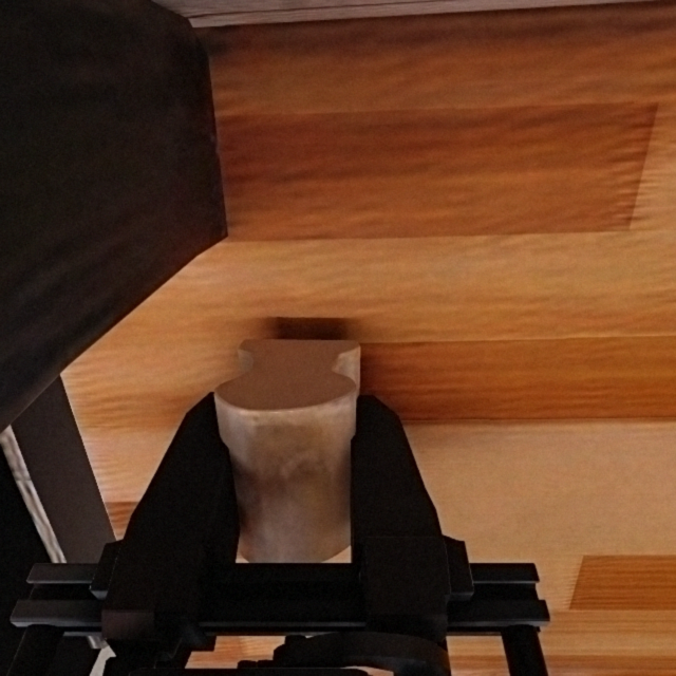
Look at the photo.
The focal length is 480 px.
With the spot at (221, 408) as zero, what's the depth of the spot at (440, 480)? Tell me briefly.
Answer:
About 60mm further away.
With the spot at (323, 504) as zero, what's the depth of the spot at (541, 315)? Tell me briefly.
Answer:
About 22mm further away.
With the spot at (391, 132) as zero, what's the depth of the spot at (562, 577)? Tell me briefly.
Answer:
About 67mm further away.
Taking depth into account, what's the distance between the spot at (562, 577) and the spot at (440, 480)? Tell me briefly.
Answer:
approx 69mm
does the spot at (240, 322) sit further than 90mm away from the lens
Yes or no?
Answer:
Yes.
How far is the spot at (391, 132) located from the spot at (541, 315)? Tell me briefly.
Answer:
Close to 65mm.
